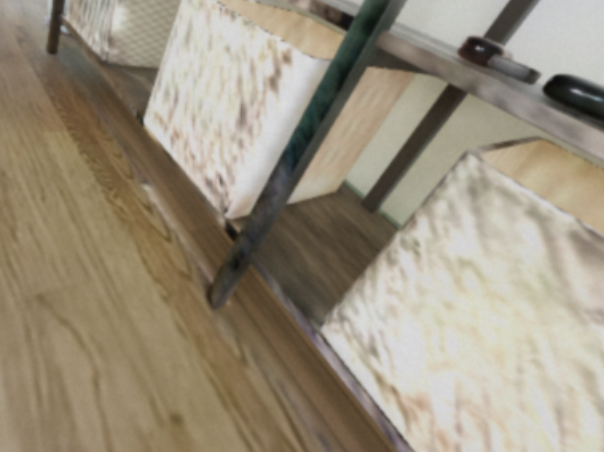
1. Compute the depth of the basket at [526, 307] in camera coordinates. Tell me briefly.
The z-distance from the camera to the basket at [526, 307] is 13.3 inches.
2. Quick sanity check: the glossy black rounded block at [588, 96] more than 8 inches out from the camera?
Yep.
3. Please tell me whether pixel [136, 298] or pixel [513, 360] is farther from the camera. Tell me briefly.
Comparing how far pixel [136, 298] and pixel [513, 360] are from the camera, the farther is pixel [136, 298].
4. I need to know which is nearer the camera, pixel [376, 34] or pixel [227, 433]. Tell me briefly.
Between pixel [227, 433] and pixel [376, 34], the nearer to the camera turns out to be pixel [376, 34].
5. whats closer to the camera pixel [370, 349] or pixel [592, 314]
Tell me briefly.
In the comparison between pixel [370, 349] and pixel [592, 314], the closer to the camera is pixel [592, 314].
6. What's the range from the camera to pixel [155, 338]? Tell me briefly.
In camera coordinates, pixel [155, 338] has a depth of 18.6 inches.
